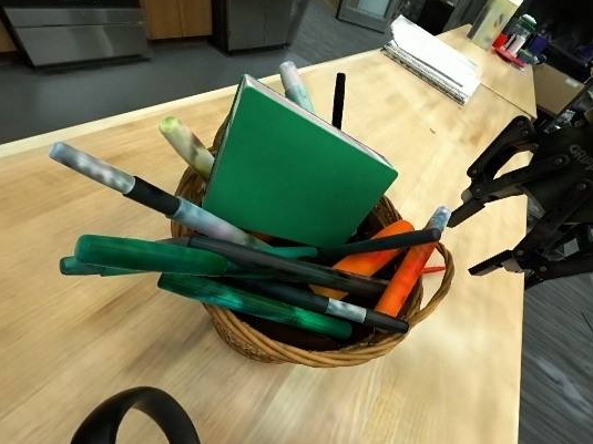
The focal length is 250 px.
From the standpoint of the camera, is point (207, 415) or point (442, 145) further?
point (442, 145)

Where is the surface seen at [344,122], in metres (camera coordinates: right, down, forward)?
(0.107, -0.191, 0.512)

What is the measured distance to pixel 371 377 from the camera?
21.7 cm

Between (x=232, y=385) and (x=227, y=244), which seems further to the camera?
(x=232, y=385)

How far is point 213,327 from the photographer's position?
0.225 meters

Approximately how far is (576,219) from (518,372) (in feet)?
0.722

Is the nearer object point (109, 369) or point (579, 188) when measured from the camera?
point (579, 188)

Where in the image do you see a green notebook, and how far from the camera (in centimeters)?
[280,154], 14.0 centimeters

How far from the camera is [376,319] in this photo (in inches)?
4.99

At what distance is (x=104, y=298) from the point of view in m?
0.228

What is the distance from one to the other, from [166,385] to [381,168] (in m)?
0.221

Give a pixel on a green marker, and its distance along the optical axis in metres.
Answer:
(229, 296), 0.122 metres

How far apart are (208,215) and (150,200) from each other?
0.087 ft

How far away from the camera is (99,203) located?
285 mm

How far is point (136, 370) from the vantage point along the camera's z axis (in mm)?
197

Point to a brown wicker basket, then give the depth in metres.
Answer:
(345, 355), 0.116 metres

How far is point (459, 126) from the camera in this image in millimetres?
667

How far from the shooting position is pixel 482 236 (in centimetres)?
39.2

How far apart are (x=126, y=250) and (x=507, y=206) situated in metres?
0.639

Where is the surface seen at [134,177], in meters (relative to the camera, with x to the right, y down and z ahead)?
(-0.060, -0.015, 0.112)
